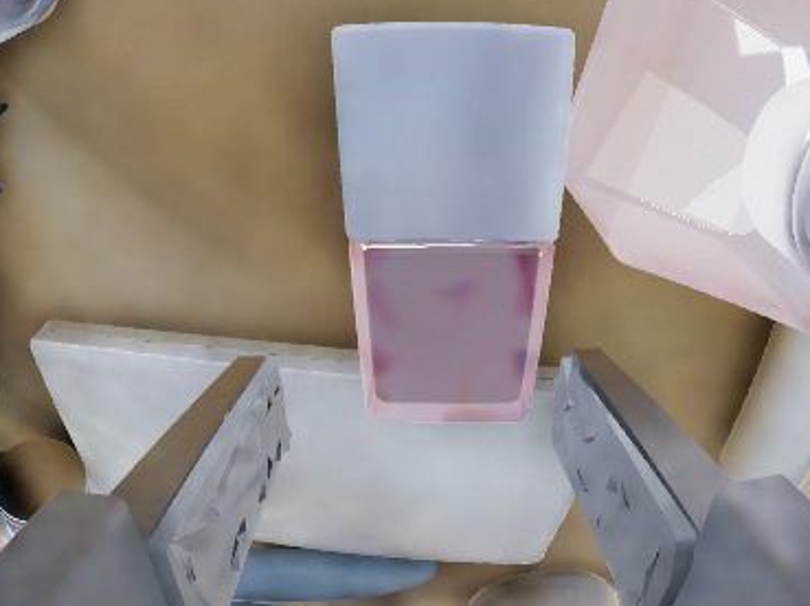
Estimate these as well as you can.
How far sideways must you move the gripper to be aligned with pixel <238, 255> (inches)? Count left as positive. 1.4
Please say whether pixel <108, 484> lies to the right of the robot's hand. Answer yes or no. No.
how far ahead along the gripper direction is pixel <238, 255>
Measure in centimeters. 2.7
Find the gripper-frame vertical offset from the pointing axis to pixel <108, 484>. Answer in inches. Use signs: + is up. -2.0
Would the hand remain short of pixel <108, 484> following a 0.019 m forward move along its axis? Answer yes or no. Yes.
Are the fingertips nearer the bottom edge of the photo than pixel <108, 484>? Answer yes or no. No.
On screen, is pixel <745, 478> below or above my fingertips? Below.
